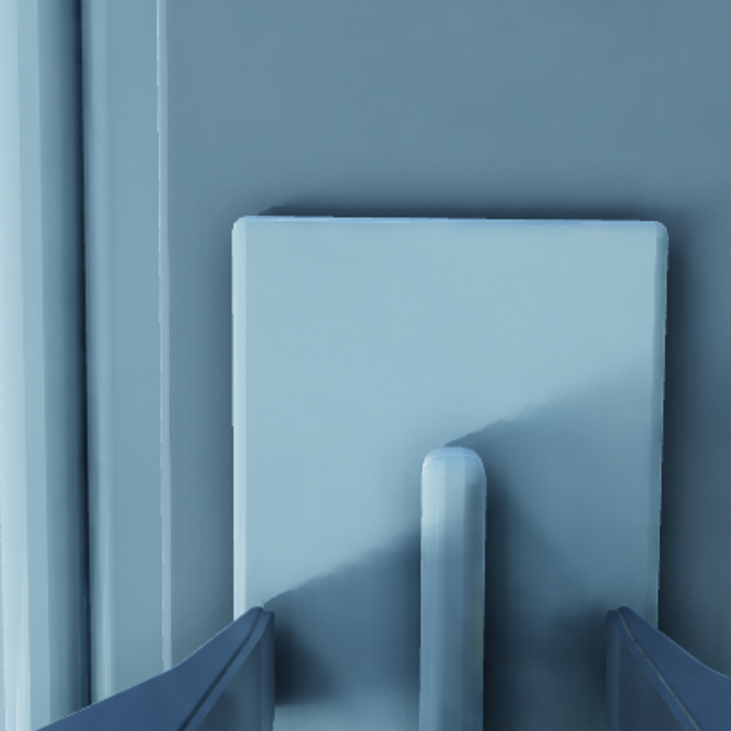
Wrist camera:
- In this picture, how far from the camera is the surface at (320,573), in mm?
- ~189 millimeters
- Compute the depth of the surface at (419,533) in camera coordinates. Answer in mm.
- ~189 millimeters
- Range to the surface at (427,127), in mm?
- ~189 millimeters
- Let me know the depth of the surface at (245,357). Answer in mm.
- ~188 millimeters
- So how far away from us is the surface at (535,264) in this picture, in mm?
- ~186 millimeters
